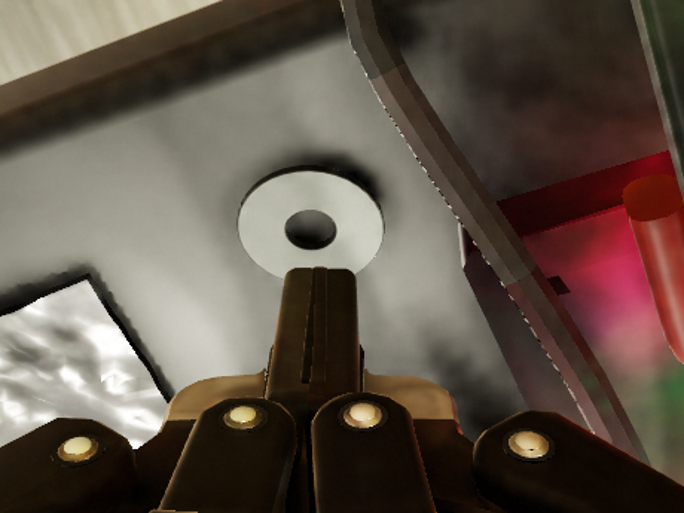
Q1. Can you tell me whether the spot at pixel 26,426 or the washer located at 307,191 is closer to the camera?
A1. the washer located at 307,191

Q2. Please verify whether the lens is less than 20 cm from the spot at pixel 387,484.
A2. yes

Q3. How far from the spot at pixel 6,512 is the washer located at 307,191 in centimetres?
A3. about 8.0 cm

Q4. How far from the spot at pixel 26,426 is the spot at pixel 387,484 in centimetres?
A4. about 12.0 cm

